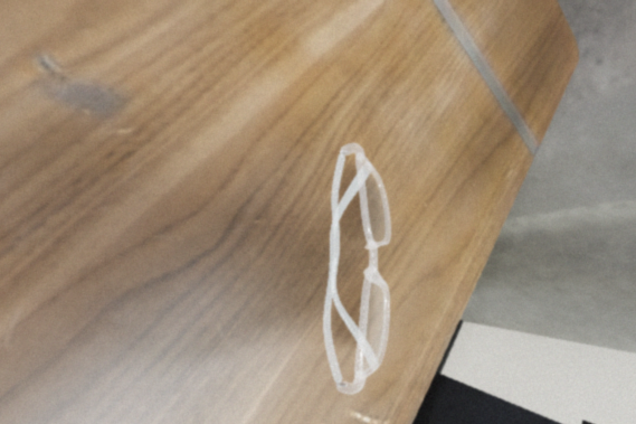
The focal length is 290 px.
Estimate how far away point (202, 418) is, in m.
0.141
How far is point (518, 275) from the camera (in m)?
0.865
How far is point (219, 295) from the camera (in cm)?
14.9
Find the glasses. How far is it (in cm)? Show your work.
Pixel: (373, 282)
Endpoints: (355, 392), (358, 145)
Size in the image = √((358 - 355)² + (392 - 145)²) = 247 px
Real size ≈ 13.2 cm
Distance = focal length · real size / size in the image = 290 · 13.2 / 247 = 15.5 cm
